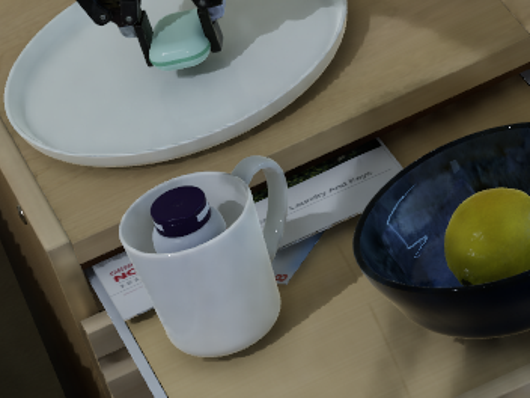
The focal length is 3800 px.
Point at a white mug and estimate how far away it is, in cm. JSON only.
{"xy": [213, 306], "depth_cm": 250.1}
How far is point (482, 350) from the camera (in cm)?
245.1
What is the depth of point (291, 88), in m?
2.682
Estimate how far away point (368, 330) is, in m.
2.510
